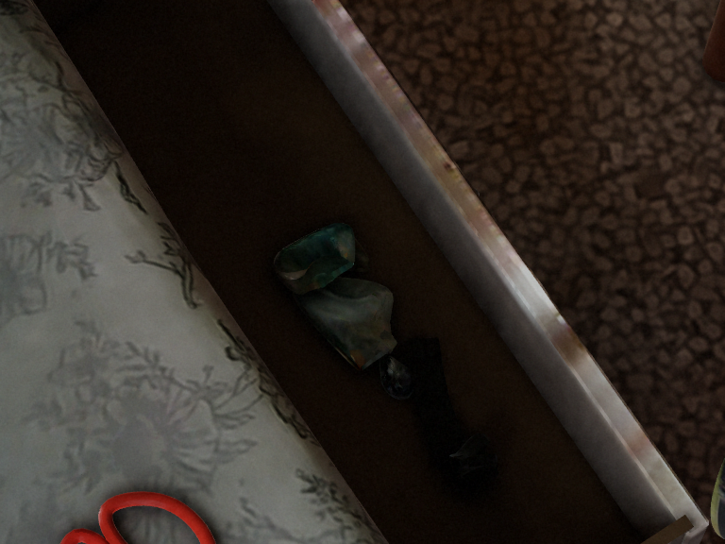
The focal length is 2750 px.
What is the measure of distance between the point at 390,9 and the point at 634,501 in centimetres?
100.1

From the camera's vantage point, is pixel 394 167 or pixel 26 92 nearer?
pixel 26 92

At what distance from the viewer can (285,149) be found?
2.088m

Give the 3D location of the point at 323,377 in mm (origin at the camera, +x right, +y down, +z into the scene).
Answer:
(-29, 78, 2032)

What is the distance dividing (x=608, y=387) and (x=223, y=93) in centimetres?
41.5

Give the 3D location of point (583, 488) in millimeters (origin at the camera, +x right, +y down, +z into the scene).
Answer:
(161, 158, 2004)

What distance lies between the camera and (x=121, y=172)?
185.3 centimetres

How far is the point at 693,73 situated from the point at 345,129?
0.796 meters

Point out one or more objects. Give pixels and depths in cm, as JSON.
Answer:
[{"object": "red handled scissors", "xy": [195, 518], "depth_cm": 176.3}, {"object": "irregular curved scrap", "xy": [351, 332], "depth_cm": 202.0}]

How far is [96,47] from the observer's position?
83.32 inches

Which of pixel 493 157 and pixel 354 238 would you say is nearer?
pixel 354 238

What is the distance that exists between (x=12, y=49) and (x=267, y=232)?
0.926 feet

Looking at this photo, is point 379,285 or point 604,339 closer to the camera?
point 379,285

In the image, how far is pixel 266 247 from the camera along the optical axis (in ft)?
6.772

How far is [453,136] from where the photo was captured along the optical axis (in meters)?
2.783

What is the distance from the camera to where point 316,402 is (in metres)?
2.026

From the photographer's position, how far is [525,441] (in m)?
2.015

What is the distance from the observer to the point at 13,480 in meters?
1.782
